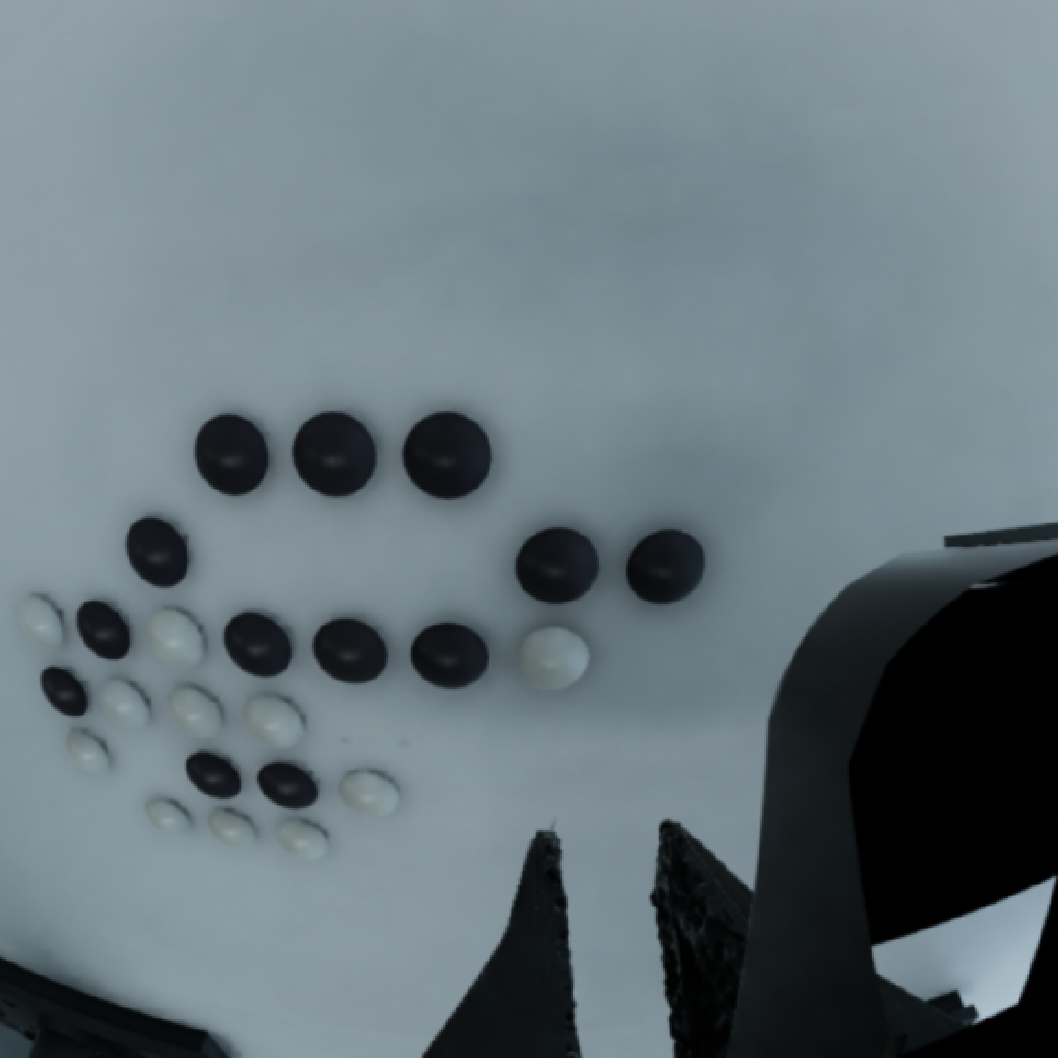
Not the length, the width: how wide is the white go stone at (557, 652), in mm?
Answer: 17 mm
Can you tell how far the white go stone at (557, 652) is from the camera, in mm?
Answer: 139 mm
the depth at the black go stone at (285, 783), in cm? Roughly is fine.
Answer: 16 cm
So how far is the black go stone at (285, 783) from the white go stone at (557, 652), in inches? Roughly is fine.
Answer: 3 in
